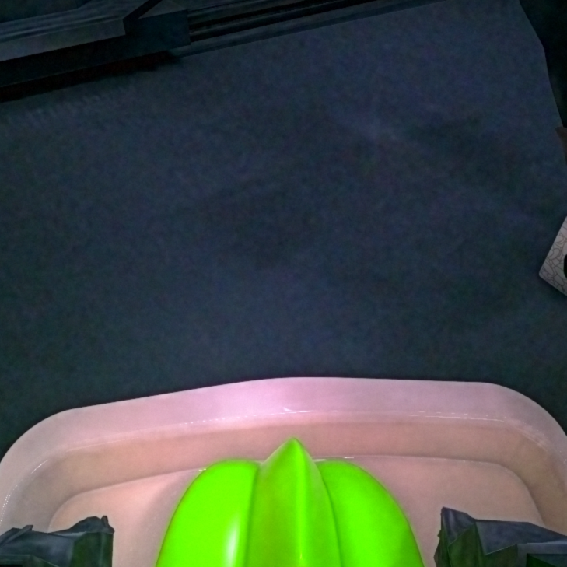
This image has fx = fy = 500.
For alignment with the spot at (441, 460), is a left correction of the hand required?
no
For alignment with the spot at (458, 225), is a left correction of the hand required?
no
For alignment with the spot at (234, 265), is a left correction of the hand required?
yes
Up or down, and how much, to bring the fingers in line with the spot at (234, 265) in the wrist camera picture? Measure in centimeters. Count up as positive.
4.8
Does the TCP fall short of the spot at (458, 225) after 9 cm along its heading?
yes
